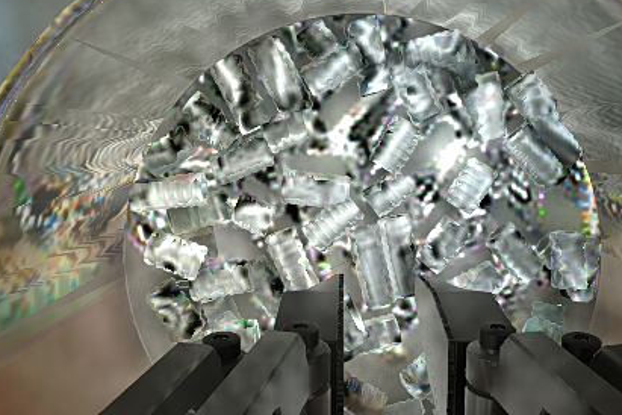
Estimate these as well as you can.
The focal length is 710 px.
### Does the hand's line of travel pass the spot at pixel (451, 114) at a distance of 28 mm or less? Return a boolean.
false

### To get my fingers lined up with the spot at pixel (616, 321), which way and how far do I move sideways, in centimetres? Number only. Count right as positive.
+6.6

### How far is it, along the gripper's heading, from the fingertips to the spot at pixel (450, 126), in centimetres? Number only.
2.8

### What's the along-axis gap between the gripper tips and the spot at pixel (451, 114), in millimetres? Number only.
28

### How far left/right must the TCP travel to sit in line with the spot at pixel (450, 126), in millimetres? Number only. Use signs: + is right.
+22

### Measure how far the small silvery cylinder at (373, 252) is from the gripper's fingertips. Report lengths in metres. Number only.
0.014

